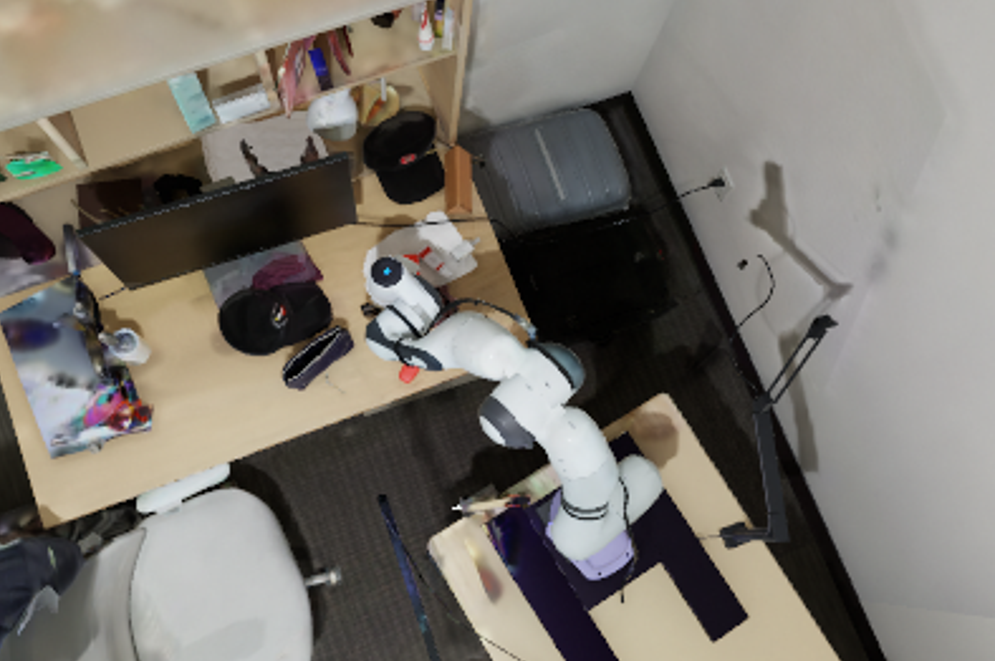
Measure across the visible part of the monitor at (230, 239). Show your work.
Actual size ≈ 53.1 cm
Edge pixels: (118, 277), (354, 199)
Size in pixels = √((354 − 118)² + (277 − 199)²) = 249 px
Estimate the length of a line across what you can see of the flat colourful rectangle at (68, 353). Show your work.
Actual size ≈ 40.1 cm
Edge pixels: (41, 290), (106, 441)
Size in pixels = √((106 − 41)² + (441 − 290)²) = 164 px
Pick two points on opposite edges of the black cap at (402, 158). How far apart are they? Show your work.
Actual size ≈ 21.9 cm
Edge pixels: (395, 116), (410, 204)
Size in pixels = √((410 − 395)² + (204 − 116)²) = 89 px
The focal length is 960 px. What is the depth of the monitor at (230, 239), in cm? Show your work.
Distance from the camera = focal length × actual size ÷ size in pixels = 960 × 53.1 ÷ 249 = 204.7 cm
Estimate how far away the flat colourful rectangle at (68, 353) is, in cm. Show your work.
Distance from the camera = focal length × actual size ÷ size in pixels = 960 × 40.1 ÷ 164 = 234.7 cm
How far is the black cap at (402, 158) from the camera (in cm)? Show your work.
Distance from the camera = focal length × actual size ÷ size in pixels = 960 × 21.9 ÷ 89 = 236.2 cm
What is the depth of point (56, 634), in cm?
200.8
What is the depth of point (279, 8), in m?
1.677
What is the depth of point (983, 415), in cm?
203.1
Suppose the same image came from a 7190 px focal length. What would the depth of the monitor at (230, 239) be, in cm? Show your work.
Distance from the camera = focal length × actual size ÷ size in pixels = 7190 × 53.1 ÷ 249 = 1533.3 cm
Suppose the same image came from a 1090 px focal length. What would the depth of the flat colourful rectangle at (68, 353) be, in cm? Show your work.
Distance from the camera = focal length × actual size ÷ size in pixels = 1090 × 40.1 ÷ 164 = 266.5 cm
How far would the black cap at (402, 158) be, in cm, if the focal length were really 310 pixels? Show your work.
Distance from the camera = focal length × actual size ÷ size in pixels = 310 × 21.9 ÷ 89 = 76.3 cm
